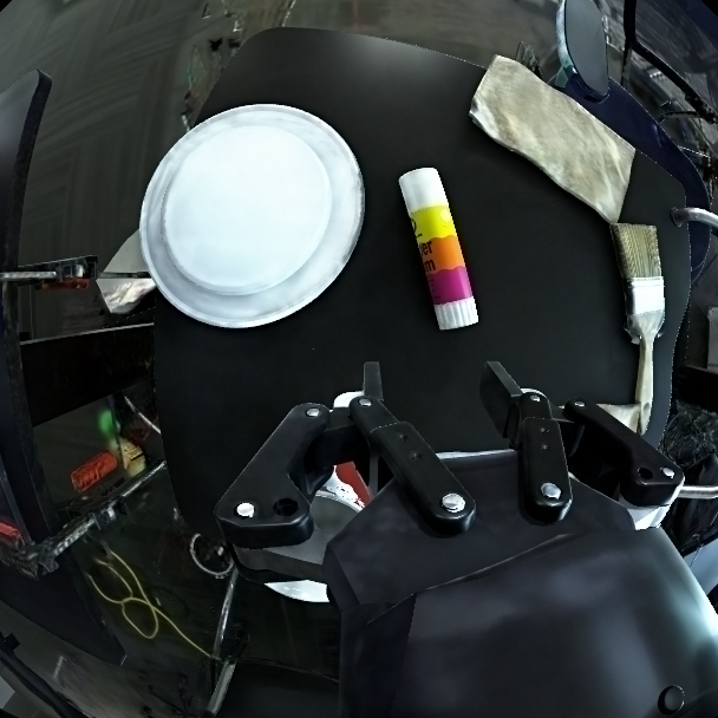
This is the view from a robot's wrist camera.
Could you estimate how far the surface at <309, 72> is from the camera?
9.0 inches

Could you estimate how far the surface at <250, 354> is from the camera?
10.5 inches

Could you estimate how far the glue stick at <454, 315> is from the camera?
9.2 inches

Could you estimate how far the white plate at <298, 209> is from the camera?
9.3 inches

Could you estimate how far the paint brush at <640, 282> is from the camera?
9.4 inches

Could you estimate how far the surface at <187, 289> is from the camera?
10.0 inches

